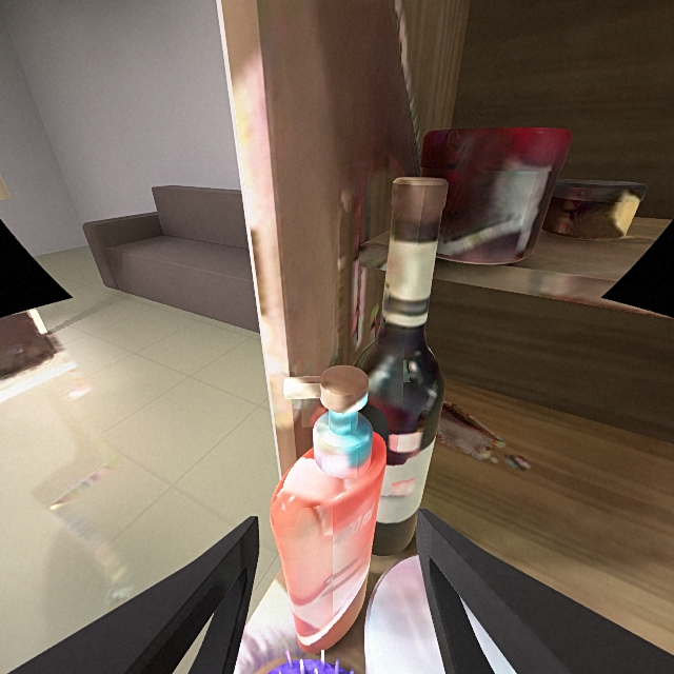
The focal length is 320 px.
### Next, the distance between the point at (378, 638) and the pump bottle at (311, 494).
about 12.2 cm

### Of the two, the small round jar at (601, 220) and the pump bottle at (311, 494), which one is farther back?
the small round jar

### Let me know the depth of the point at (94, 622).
about 5.5 cm

